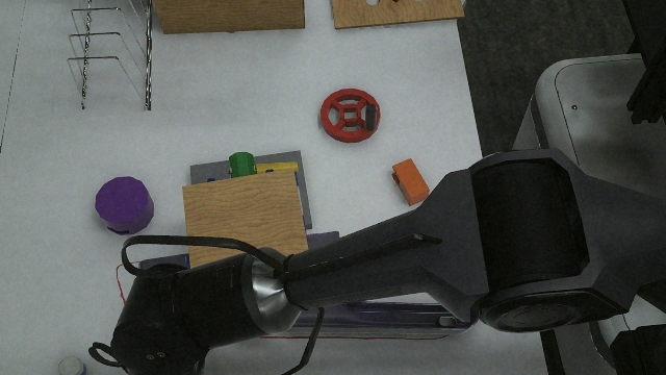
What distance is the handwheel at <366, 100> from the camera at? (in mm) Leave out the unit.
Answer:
924
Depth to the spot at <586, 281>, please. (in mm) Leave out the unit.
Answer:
403
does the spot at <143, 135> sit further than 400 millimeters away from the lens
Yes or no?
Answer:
Yes.
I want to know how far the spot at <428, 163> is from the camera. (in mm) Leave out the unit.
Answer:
894
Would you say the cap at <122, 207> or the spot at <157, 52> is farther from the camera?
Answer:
spot at <157, 52>
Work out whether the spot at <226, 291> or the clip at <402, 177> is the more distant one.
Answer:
clip at <402, 177>
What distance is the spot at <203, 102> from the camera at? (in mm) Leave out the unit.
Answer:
939
